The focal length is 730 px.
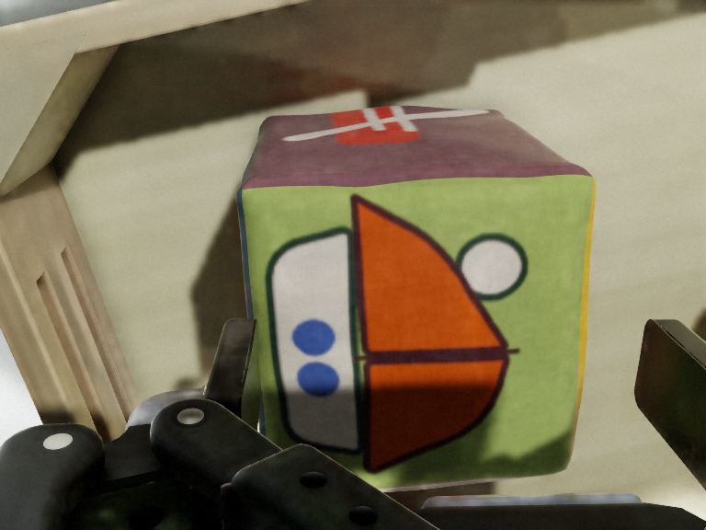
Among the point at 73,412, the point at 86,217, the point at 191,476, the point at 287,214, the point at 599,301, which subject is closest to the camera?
the point at 191,476

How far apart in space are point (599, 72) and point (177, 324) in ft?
0.511

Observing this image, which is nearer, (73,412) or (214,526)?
(214,526)

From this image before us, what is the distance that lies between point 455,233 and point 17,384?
0.176 meters

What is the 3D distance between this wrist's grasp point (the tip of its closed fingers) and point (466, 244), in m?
0.029

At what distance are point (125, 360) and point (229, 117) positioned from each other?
0.090 meters

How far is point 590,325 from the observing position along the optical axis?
0.252 metres

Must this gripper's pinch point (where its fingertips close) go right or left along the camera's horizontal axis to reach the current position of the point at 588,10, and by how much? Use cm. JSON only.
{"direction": "right", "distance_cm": 4.8}

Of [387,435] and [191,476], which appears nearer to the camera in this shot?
[191,476]

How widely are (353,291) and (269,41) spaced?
9.3cm

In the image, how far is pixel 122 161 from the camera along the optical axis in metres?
0.220

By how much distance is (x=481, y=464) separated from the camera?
0.172m

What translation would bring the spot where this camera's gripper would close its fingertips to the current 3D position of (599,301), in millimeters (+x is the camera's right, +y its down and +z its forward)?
(63, -3, 76)

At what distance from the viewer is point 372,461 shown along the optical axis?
17.1 centimetres

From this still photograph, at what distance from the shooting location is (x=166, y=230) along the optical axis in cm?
22.9

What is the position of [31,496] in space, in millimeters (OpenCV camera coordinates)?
(-41, 30, 93)

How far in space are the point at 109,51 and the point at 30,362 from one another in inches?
3.39

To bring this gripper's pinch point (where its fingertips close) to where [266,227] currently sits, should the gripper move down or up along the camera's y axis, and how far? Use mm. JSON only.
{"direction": "up", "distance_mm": 23}

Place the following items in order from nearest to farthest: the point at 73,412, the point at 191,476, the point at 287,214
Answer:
the point at 191,476 → the point at 287,214 → the point at 73,412

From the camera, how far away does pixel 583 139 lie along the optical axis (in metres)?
0.228

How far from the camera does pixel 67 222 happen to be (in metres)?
0.221

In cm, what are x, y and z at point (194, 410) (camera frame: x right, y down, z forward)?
(-2.4, 2.2, 11.2)

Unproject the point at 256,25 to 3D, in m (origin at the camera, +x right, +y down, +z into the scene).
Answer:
(-0.028, -0.069, 0.209)

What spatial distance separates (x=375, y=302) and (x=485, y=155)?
0.135ft

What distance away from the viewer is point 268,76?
0.703 ft

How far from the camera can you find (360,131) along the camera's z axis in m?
0.184
